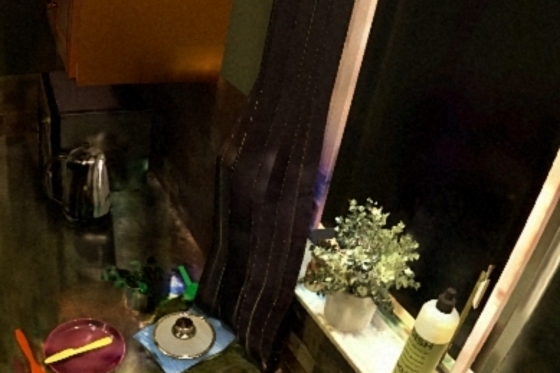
need width of the pot lid
(Unit: centimetres) Answer: 15.1 centimeters
The potted plant at pixel (347,313) is how far from the camera, in centimetres? Answer: 88.1 centimeters
From where this photo was taken, how far away is the steel kettle, in centimetres? Answer: 140.1 centimeters
